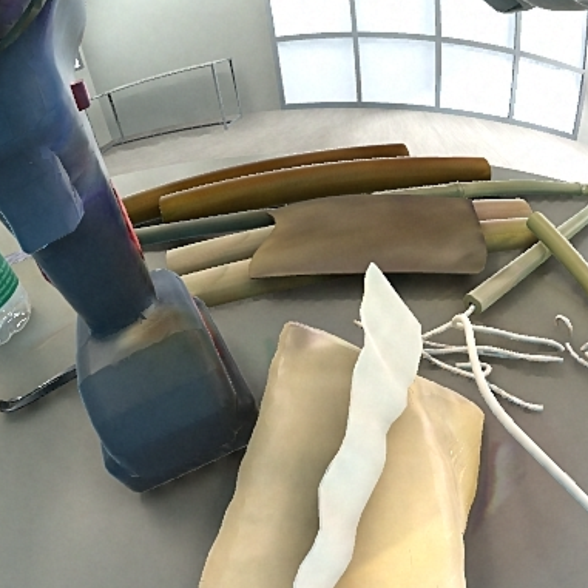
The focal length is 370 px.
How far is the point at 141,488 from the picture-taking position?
13.8 centimetres

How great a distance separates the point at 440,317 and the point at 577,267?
12.3cm

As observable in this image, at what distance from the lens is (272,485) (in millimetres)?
96

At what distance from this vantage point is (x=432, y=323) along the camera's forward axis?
0.701ft

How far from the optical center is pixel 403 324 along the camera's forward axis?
0.13m

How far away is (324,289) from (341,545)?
0.607ft

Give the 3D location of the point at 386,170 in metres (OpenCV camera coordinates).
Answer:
(0.087, -0.119, 0.331)

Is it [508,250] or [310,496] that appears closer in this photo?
[310,496]

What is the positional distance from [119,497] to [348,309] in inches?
6.71

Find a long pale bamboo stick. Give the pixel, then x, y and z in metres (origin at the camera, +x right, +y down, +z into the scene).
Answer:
[503, 281], at (0.139, -0.014, 0.219)

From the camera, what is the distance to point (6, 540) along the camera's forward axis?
122 millimetres

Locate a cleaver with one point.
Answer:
[394,233]

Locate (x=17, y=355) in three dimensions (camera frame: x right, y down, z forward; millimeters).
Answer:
(-223, 38, 235)

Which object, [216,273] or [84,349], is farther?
[216,273]

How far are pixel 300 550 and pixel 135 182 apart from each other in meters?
0.52

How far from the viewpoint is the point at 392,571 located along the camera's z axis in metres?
0.07

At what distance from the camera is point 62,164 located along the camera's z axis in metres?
0.07

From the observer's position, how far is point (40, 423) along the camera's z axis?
18.3 cm

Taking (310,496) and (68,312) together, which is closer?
(310,496)
